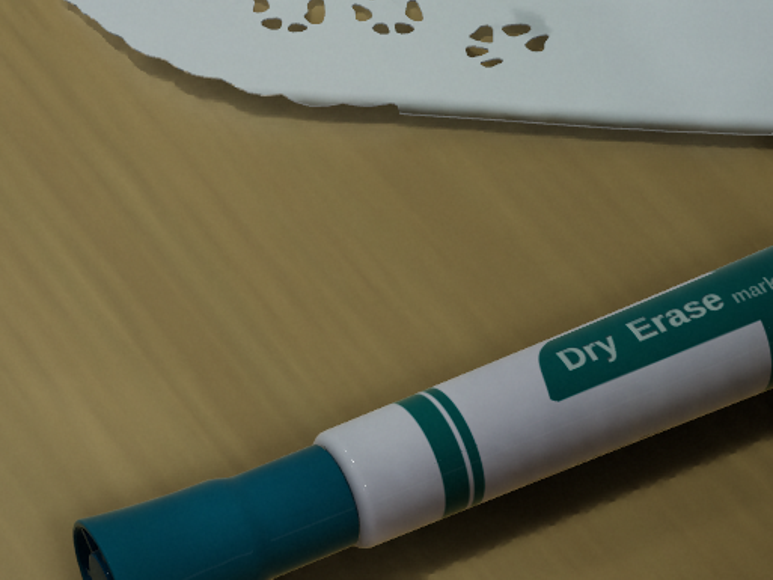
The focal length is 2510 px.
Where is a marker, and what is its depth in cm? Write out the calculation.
Position in the image: (419, 463)
Edges: (541, 342), (589, 459)
Apparent span = √((589 − 541)² + (459 − 342)²) = 126 px
Physical span ≈ 1.7 cm
Depth = focal length × physical span ÷ apparent span = 2510 × 1.7 ÷ 126 = 33.9 cm
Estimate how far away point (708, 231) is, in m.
0.379
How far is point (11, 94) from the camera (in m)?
0.392
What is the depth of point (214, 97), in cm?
39.3
